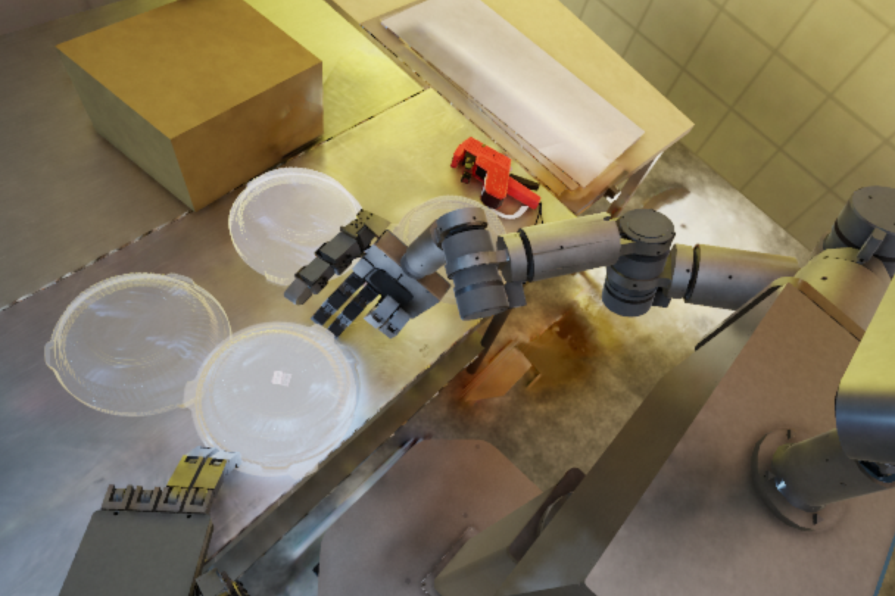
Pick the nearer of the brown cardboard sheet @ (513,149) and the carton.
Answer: Should be the carton.
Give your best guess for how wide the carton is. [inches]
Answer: My estimate is 15.2 inches.
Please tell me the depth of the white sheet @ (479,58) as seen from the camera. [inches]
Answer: Maybe 56.5 inches.
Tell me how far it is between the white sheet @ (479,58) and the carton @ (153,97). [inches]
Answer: Around 32.4 inches.
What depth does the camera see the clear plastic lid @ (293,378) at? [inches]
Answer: Its depth is about 32.6 inches.
